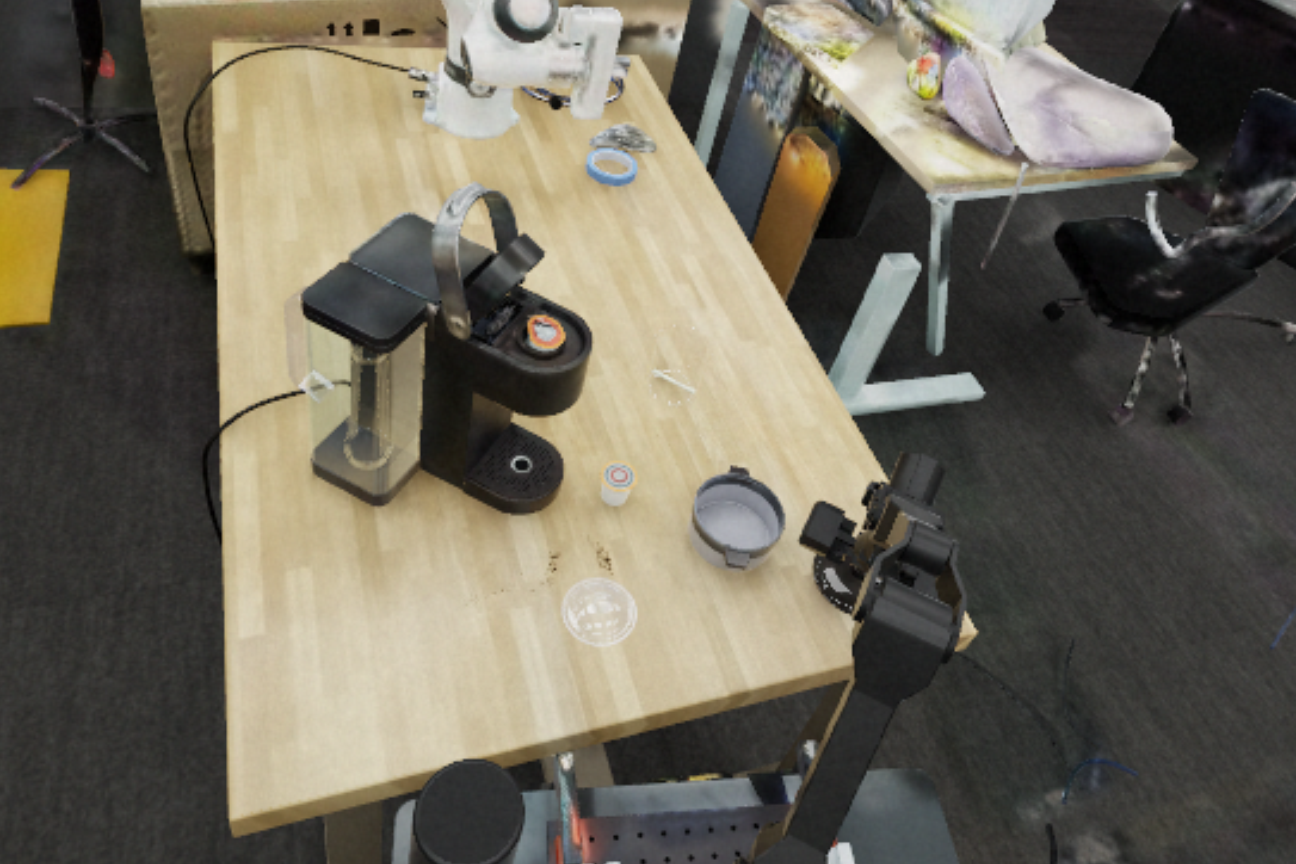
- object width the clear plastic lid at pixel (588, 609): 92 mm
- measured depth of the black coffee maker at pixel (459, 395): 1162 mm
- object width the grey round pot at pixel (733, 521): 130 mm
